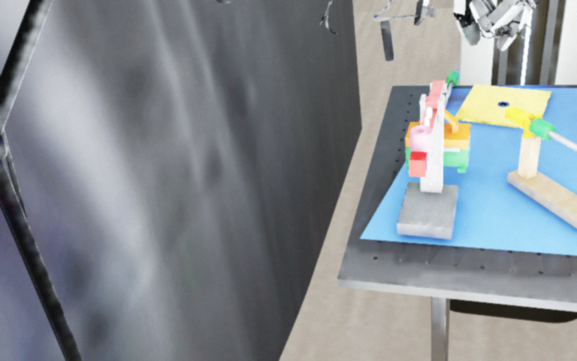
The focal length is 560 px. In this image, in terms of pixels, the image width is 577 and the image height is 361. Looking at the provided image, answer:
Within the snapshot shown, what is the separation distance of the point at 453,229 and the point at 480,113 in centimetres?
28.5

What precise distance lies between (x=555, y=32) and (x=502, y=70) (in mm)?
129

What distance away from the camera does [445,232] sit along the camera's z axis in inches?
25.93

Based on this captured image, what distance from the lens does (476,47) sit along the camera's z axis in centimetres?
127.0

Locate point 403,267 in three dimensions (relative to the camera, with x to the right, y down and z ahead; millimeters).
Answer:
(132, 100, 642)

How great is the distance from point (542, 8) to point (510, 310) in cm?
73.1

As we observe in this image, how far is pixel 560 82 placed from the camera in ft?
4.08

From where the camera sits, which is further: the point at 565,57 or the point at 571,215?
the point at 565,57

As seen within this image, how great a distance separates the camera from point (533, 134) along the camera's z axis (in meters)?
0.69

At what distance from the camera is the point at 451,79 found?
3.218ft

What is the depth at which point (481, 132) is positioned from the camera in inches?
33.55

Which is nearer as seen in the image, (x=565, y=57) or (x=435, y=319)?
(x=435, y=319)

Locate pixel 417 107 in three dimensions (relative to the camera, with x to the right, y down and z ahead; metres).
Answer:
(0.219, -0.123, 0.945)

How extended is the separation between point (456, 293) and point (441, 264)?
0.04 m

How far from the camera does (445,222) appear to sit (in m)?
0.66

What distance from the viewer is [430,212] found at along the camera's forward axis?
2.238 ft

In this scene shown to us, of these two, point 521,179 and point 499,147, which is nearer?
point 521,179
